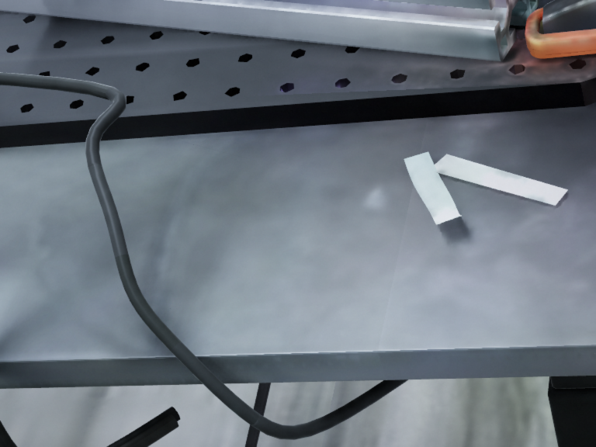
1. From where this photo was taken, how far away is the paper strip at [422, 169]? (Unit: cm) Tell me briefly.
The paper strip at [422, 169] appears at a camera distance of 64.2 centimetres.
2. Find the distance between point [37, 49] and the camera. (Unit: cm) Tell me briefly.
The z-distance from the camera to point [37, 49] is 76.9 centimetres.
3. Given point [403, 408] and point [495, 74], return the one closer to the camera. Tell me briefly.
Between point [495, 74] and point [403, 408], the nearer to the camera turns out to be point [495, 74].
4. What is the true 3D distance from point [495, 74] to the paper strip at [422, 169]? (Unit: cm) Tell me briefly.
Point [495, 74] and the paper strip at [422, 169] sit about 5.6 centimetres from each other.
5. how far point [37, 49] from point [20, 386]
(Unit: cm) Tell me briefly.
A string stretched from point [37, 49] to point [20, 386] would measure 20.7 centimetres.
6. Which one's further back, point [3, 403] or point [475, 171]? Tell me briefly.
Out of point [3, 403] and point [475, 171], the one further from the camera is point [3, 403].
